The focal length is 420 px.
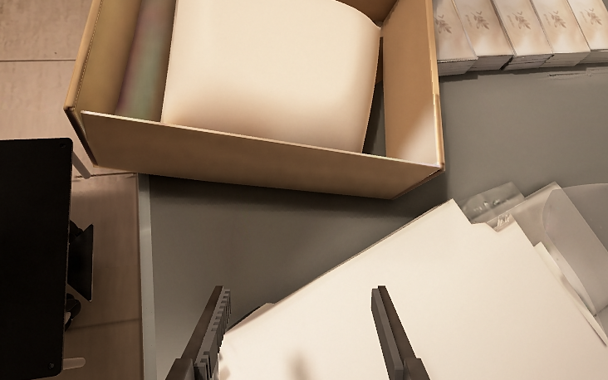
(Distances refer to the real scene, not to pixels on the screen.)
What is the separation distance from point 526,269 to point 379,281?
132 mm

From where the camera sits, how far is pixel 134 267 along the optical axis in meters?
1.183

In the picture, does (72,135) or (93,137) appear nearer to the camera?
(93,137)

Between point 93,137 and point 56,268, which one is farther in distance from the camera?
point 56,268

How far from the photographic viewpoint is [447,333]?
1.051 ft

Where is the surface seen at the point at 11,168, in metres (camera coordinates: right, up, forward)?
(-0.630, 0.048, 0.902)

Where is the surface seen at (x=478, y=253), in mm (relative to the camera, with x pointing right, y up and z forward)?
(146, -53, 348)

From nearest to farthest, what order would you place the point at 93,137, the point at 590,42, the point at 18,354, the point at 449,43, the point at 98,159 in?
the point at 93,137 < the point at 98,159 < the point at 449,43 < the point at 590,42 < the point at 18,354

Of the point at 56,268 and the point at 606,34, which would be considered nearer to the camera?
the point at 606,34

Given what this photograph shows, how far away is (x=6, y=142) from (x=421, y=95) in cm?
94.2

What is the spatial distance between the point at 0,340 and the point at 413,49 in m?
0.889

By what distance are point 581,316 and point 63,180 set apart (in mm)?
953

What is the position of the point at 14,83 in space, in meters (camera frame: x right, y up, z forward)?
(-0.904, 0.334, 1.307)

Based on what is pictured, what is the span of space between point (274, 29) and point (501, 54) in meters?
0.251

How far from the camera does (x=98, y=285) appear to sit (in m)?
1.152

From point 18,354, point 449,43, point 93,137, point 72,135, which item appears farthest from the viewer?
point 72,135

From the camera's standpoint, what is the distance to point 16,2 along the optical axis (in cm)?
140.5

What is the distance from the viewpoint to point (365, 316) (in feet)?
1.027

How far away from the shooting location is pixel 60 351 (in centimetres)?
80.3

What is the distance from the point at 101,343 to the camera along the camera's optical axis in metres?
1.106

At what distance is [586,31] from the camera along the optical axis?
1.564 ft

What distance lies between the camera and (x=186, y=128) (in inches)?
10.66

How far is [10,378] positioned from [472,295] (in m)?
0.848
